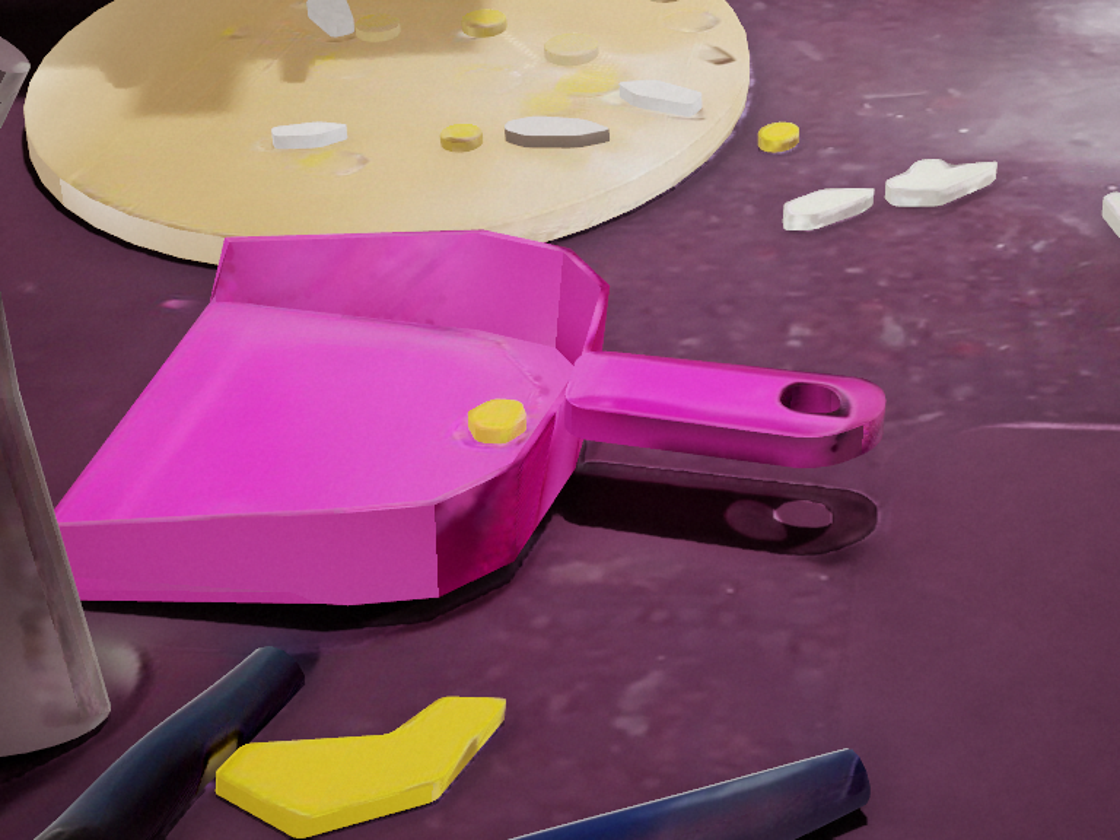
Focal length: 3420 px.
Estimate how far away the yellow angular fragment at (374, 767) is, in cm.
70.2
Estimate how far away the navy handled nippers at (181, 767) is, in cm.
70.2
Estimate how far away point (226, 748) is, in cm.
71.2
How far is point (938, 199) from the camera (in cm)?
90.7
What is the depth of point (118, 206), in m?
0.914
